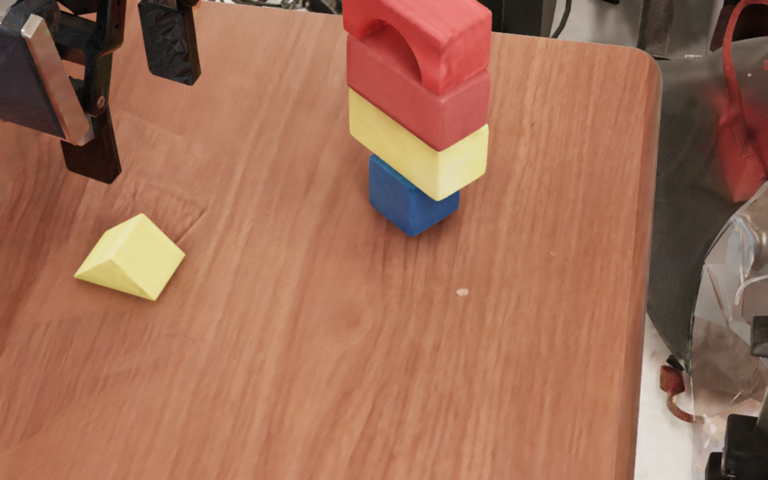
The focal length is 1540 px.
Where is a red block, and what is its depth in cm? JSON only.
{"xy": [397, 67], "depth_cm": 63.5}
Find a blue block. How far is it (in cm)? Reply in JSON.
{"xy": [397, 207], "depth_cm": 68.6}
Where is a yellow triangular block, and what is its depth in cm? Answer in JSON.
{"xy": [138, 268], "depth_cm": 66.2}
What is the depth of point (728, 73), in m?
1.48
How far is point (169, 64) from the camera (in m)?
0.63
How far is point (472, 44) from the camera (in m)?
0.62
